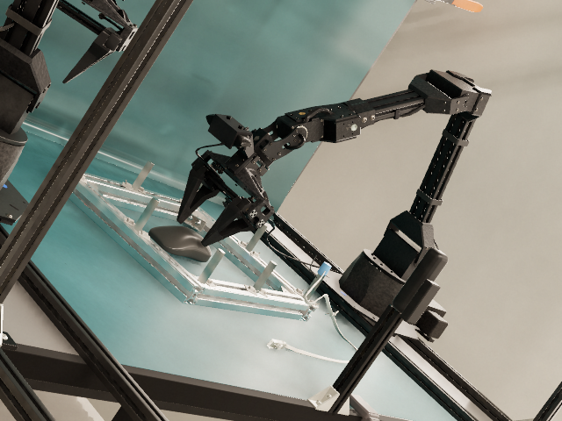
- estimated depth of the mouse seen at (184, 239) (cm): 177
- the white cable seen at (332, 317) distance from lens (cm): 192
- the spot at pixel (181, 275) depth from viewpoint (cm): 159
- the spot at pixel (35, 297)/the spot at pixel (361, 34) farther from lens: spot at pixel (361, 34)
- estimated 3D distance, the spot at pixel (514, 248) to the spot at pixel (193, 289) (cm): 98
